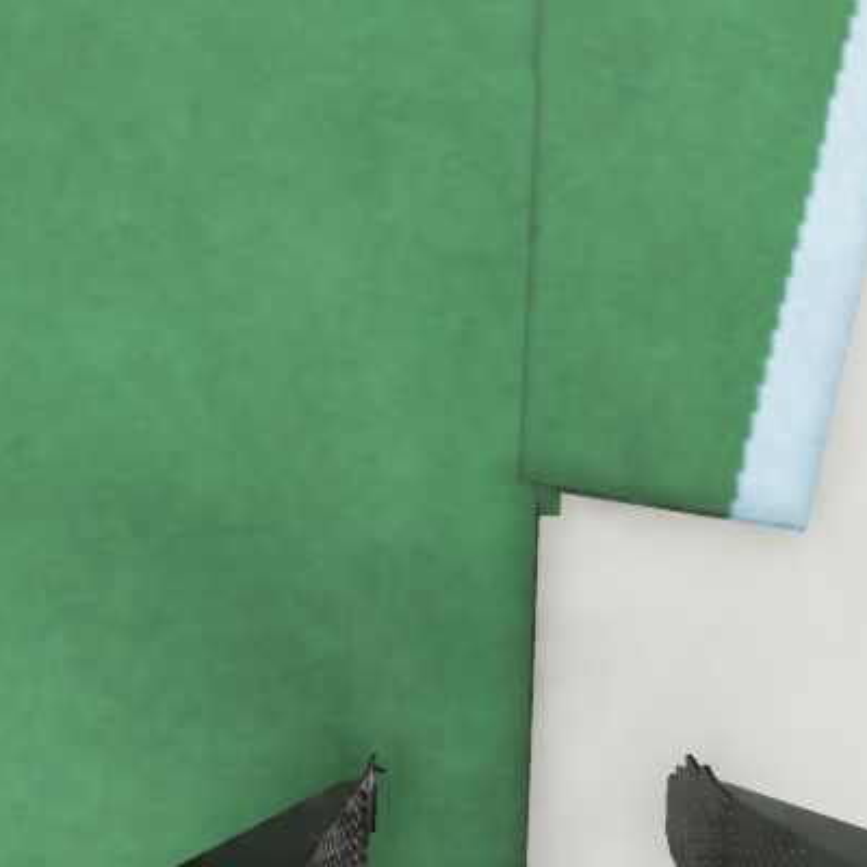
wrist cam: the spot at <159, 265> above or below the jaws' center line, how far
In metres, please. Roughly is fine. 0.08 m up.
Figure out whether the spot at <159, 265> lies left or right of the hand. Left.
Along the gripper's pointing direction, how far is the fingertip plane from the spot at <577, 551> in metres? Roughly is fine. 0.02 m.
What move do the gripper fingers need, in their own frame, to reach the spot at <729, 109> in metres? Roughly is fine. 0.04 m to the right; 0.11 m up; 0.02 m forward.
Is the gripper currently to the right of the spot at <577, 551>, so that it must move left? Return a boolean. False
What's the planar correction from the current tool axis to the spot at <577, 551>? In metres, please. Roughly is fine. 0.01 m to the right; 0.03 m up.
